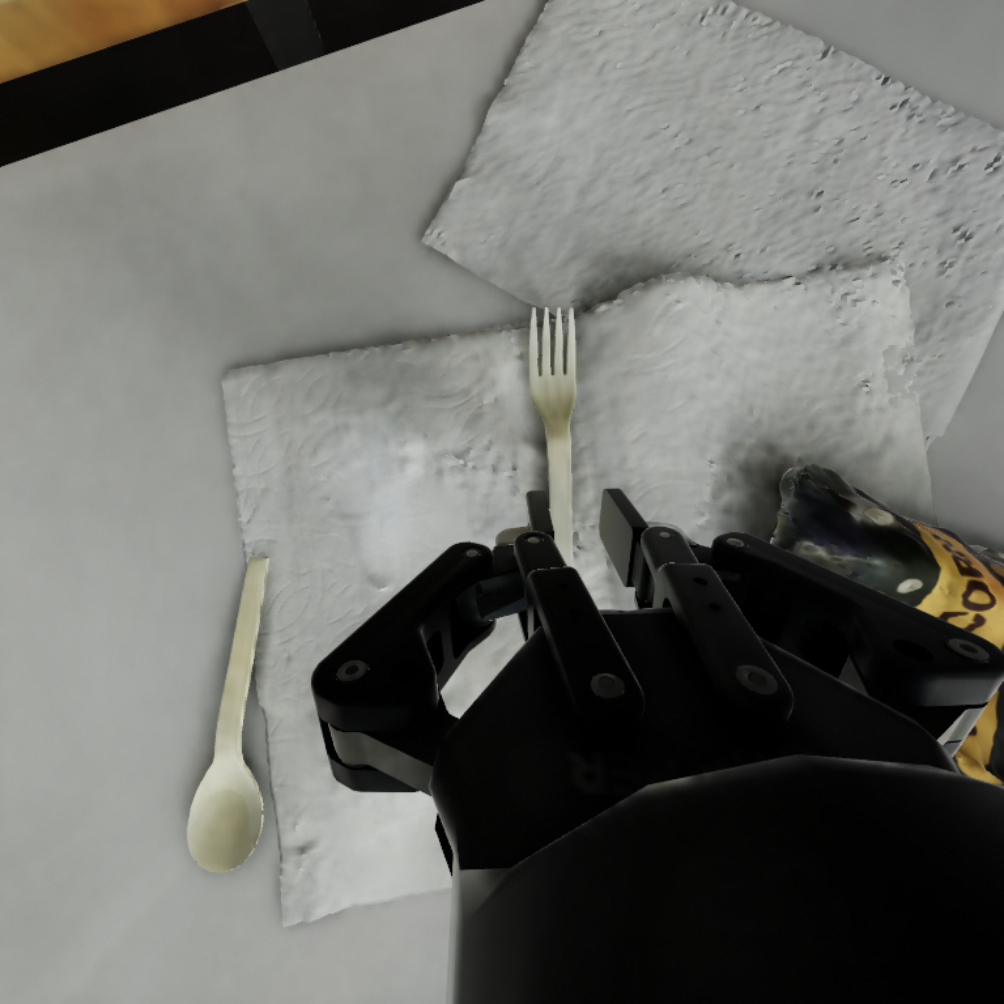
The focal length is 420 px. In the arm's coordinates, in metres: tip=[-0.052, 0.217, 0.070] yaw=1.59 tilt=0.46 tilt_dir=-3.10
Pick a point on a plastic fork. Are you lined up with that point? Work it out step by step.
Plastic fork: pixel (554, 398)
Spot straight below the gripper: (558, 512)
Error right in the picture: about 0.001 m
Error up in the picture: about 0.058 m
Picture right, in the arm's axes = (cos(yaw), sin(yaw)) = (cos(1.59), sin(1.59)) = (-0.019, 1.000)
Picture up, in the arm's axes = (-sin(yaw), cos(yaw)) = (-1.000, -0.019)
Move = error right * picture right + error up * picture up = 0.001 * (-0.019, 1.000) + 0.058 * (-1.000, -0.019) = (-0.058, 0.000) m
New position = tip + move = (-0.052, 0.217) + (-0.058, 0.000) = (-0.110, 0.217) m
Length of the move = sqrt((-0.058)^2 + 0.000^2) = 0.058 m
Lined up (within 0.02 m)? 0.058 >= 0.02, so no
